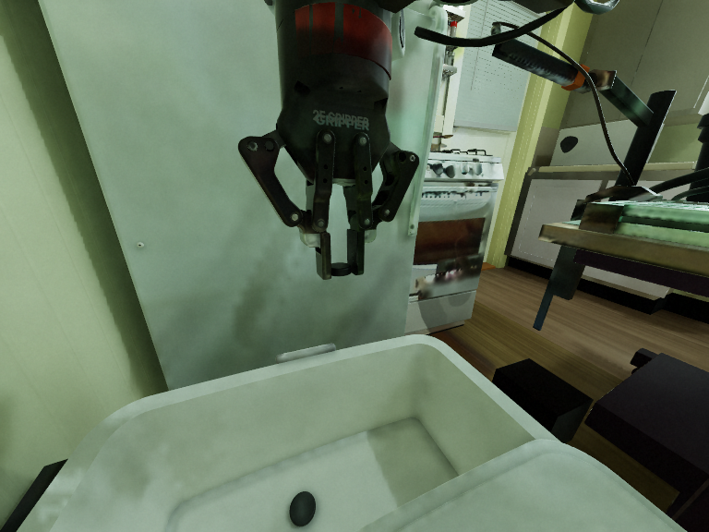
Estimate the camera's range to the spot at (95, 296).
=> Approximately 452mm.
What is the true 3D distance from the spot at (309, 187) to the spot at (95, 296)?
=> Approximately 560mm.
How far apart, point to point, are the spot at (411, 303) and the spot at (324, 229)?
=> Approximately 1070mm.
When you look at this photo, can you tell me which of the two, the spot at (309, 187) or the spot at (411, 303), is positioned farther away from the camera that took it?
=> The spot at (411, 303).
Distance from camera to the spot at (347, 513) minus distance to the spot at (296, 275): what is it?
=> Approximately -356mm.
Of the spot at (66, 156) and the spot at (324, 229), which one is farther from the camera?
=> The spot at (66, 156).
